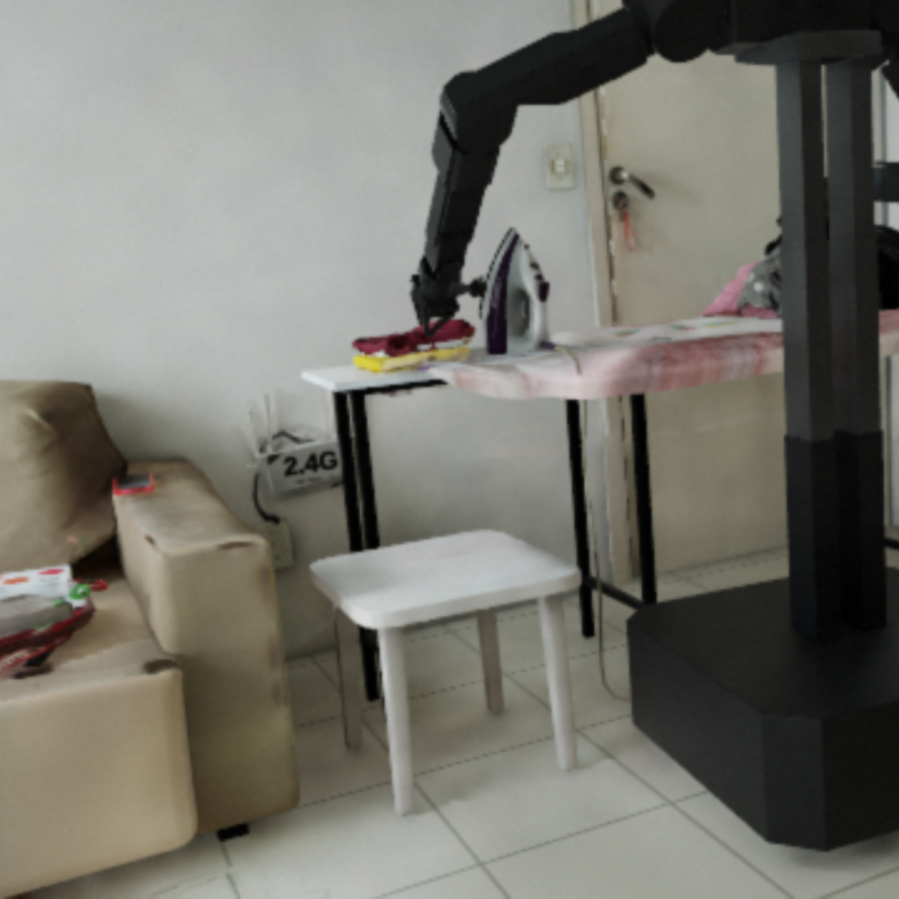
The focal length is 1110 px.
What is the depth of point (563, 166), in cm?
287.6
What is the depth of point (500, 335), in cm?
224.2
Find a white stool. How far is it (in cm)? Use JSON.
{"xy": [445, 568], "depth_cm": 204.8}
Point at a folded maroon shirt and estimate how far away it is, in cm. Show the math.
Position in the image: (453, 330)
Edges: (354, 350), (474, 330)
Size in the image = √((474 - 354)² + (350 - 330)²) = 122 px
Physical size ≈ 24.2 cm
Depth = focal length · physical size / size in the image = 1110 · 24.2 / 122 = 220.2 cm
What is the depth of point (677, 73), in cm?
300.0
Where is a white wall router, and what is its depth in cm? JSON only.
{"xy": [318, 465], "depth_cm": 269.1}
